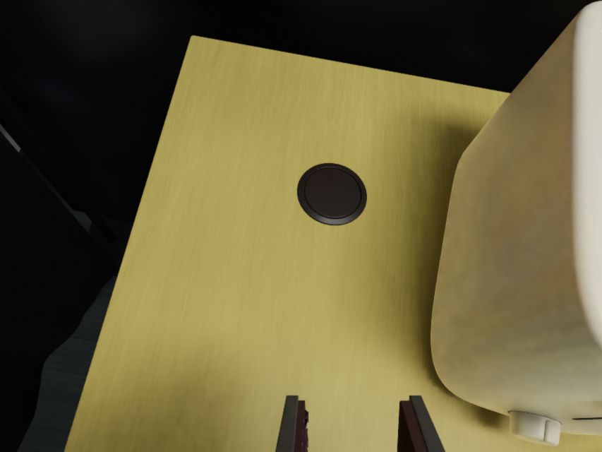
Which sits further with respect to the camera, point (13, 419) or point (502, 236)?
point (13, 419)

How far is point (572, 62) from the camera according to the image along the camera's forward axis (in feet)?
0.683

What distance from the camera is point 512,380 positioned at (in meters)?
0.205

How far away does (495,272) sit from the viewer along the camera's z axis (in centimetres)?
21.7

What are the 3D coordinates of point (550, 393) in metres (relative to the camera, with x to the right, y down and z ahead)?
(0.120, 0.080, 0.192)

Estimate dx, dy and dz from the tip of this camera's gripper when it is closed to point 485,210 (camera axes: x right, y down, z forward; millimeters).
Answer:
(100, -69, 134)

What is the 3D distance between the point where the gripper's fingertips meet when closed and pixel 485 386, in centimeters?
14.4

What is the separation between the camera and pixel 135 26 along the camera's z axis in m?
0.463

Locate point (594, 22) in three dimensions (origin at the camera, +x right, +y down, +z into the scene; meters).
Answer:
(0.160, -0.111, 0.218)

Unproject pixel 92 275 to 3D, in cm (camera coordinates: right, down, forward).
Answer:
(-44.7, 10.6, 92.0)

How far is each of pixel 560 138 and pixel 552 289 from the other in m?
0.077

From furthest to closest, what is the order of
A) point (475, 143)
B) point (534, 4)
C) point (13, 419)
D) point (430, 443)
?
point (13, 419)
point (534, 4)
point (475, 143)
point (430, 443)

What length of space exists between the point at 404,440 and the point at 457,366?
0.153m

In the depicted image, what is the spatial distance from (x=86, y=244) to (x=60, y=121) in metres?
0.242

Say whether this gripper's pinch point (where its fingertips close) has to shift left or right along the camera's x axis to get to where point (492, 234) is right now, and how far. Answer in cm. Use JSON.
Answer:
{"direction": "right", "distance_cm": 9.5}

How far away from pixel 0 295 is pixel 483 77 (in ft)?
2.651

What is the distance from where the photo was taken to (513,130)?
25.3 cm

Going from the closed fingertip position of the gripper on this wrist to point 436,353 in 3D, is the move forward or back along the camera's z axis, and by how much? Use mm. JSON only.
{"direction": "forward", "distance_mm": 151}

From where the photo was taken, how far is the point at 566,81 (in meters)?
0.207

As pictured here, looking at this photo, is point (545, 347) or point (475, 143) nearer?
point (545, 347)

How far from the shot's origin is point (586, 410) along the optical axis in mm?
198

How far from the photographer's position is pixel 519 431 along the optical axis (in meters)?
0.239

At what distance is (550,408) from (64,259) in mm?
813

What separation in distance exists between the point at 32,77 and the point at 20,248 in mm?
280

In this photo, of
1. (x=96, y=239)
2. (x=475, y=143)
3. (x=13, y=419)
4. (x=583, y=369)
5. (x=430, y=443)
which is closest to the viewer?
(x=430, y=443)

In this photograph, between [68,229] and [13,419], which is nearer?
[68,229]

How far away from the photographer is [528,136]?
230 mm
